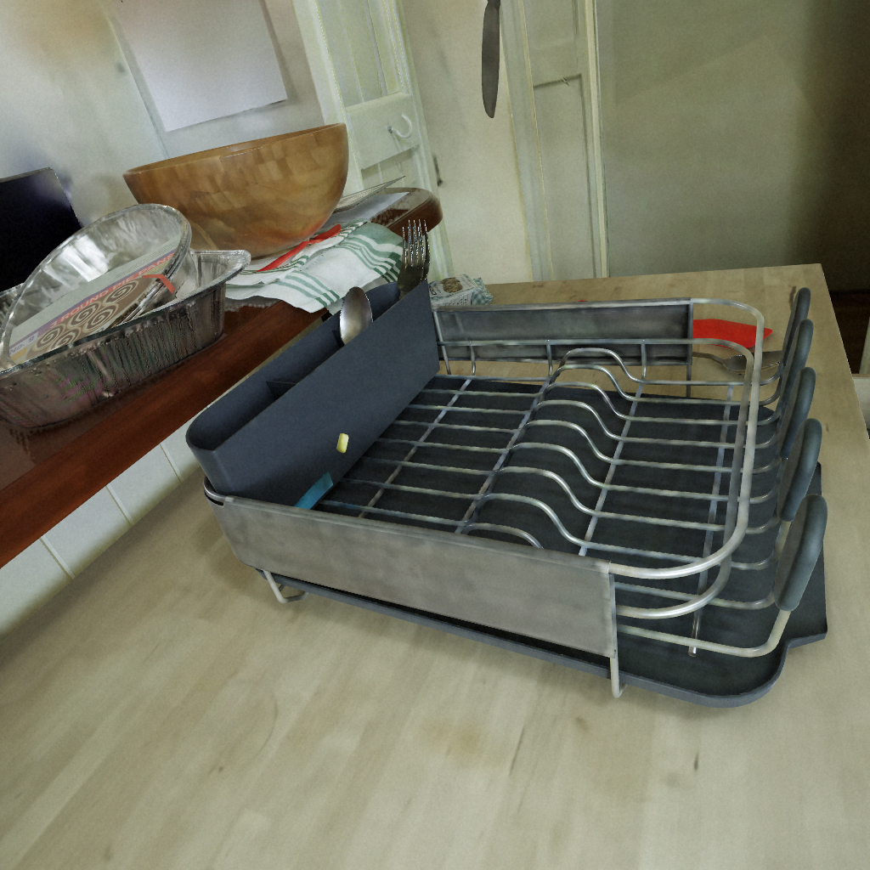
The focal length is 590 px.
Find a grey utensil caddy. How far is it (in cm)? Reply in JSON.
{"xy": [266, 417], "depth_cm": 41.4}
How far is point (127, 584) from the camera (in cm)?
53.0
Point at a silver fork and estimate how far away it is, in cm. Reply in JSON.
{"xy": [414, 273], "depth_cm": 58.8}
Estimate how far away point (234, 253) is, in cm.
55.1
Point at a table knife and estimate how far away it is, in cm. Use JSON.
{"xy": [488, 103], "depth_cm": 57.7}
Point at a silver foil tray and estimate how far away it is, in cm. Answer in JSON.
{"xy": [30, 399], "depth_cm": 42.9}
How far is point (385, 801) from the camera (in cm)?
32.7
